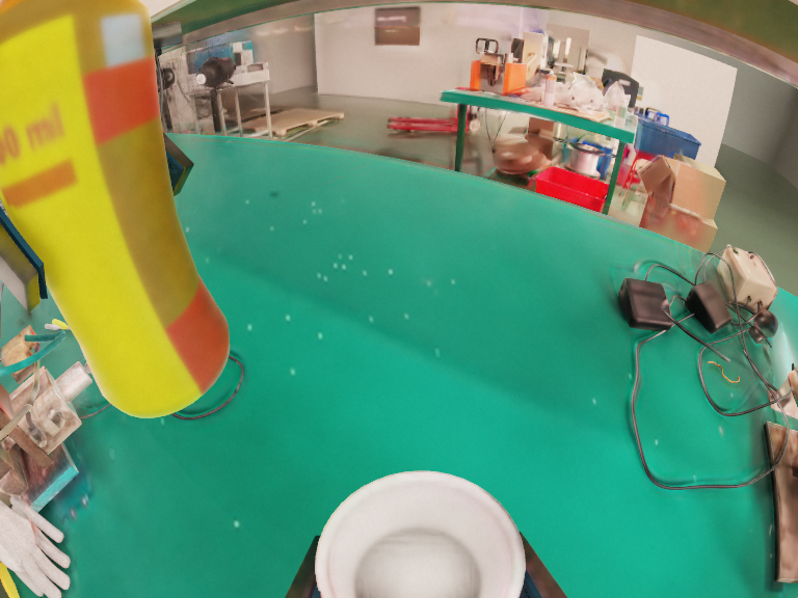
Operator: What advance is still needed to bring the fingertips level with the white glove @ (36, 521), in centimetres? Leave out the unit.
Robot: 10.8
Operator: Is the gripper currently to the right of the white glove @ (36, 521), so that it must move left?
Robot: Yes.
